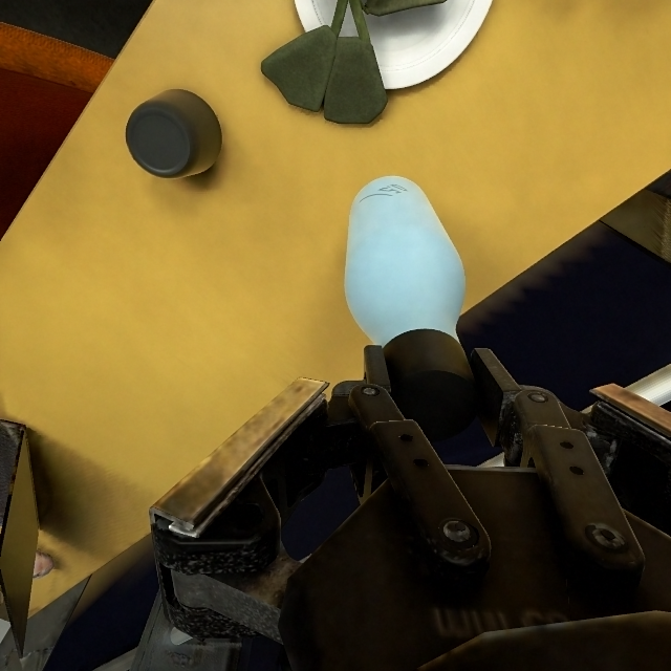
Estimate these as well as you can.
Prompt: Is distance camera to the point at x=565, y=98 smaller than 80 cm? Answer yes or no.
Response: Yes.

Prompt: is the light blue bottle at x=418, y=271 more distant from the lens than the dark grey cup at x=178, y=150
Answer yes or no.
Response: No.

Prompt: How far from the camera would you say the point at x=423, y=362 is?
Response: Approx. 14.8 cm.

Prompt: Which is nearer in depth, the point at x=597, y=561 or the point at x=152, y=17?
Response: The point at x=597, y=561.

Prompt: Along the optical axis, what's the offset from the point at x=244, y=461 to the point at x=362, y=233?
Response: Approx. 16.4 cm.

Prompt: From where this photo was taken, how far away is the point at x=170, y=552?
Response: Approx. 7.5 cm.

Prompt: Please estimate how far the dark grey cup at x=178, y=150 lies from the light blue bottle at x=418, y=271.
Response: Approx. 28.7 cm.

